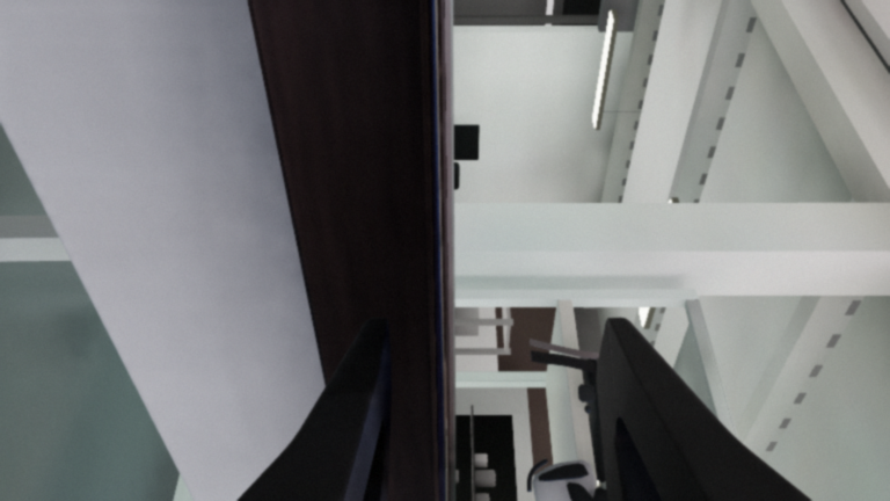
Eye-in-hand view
Operator: Let me know if the spot at pixel 119,183 or the spot at pixel 121,312 is nearer to the fingertips.
Robot: Closer one's the spot at pixel 119,183.
Operator: Determine the left-right offset of the spot at pixel 6,49 from the fingertips. Answer in cm.
Robot: Around 8.6cm to the left.
Operator: What's the remaining forward stroke to the spot at pixel 6,49, in cm?
Robot: Still 4.5cm.
